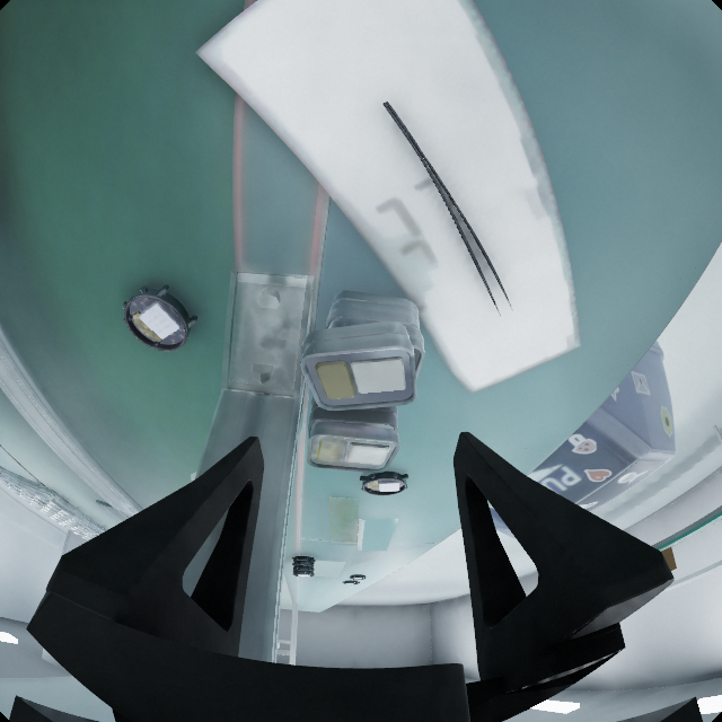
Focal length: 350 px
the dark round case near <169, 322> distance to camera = 172 mm
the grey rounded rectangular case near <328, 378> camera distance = 138 mm
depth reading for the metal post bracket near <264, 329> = 165 mm
